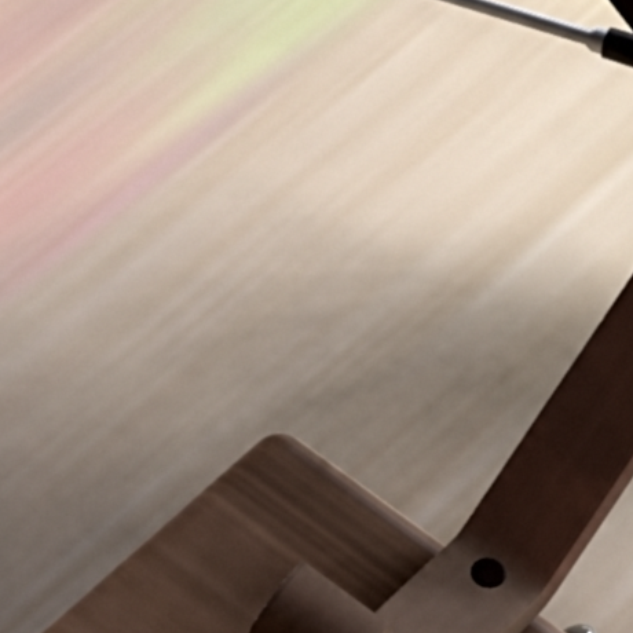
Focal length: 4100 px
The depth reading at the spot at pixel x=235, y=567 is 913 mm.
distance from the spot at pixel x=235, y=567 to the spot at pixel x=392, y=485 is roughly 96 mm
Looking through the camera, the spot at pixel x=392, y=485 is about 1001 mm away.
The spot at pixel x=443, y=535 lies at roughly 992 mm from the camera.
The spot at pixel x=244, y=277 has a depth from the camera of 1039 mm.
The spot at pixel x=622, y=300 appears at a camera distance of 913 mm.
